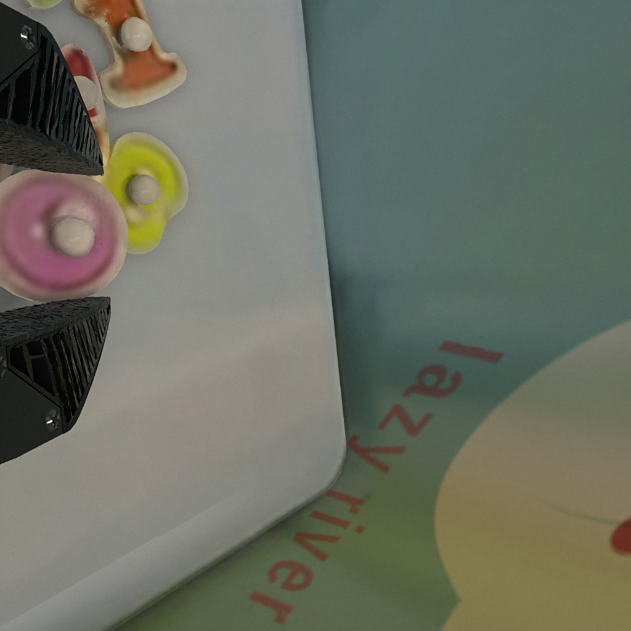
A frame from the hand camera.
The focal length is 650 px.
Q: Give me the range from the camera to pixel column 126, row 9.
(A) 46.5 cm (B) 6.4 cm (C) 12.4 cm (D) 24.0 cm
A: D
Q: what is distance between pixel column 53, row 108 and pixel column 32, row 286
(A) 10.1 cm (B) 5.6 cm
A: B
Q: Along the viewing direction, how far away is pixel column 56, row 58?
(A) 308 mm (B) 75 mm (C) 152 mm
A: C
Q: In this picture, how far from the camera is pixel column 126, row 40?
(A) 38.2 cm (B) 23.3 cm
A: B
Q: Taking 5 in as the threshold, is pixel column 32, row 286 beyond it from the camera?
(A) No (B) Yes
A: B
